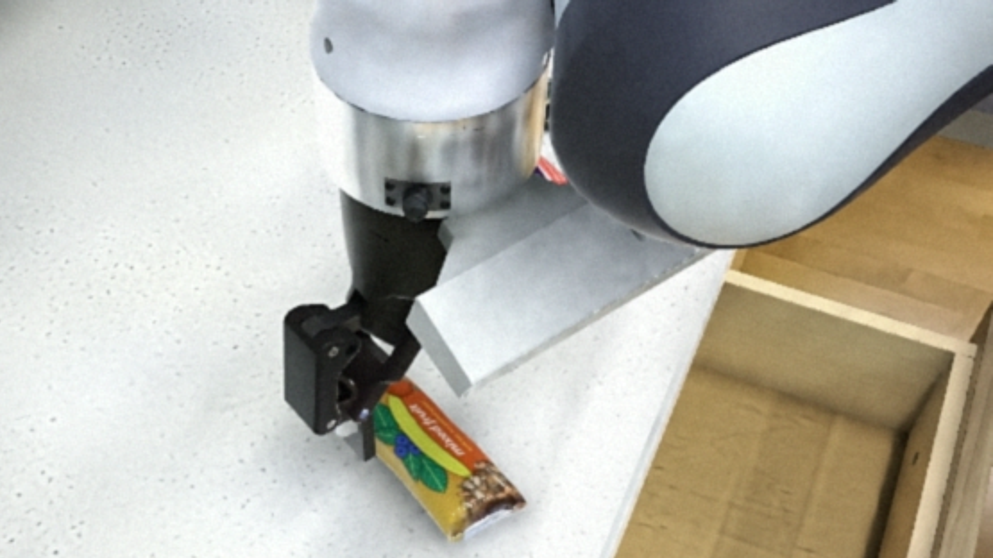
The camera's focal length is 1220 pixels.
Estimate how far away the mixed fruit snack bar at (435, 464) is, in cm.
65.6
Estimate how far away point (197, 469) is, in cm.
65.8
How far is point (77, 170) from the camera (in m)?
0.798
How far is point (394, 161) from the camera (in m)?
0.436
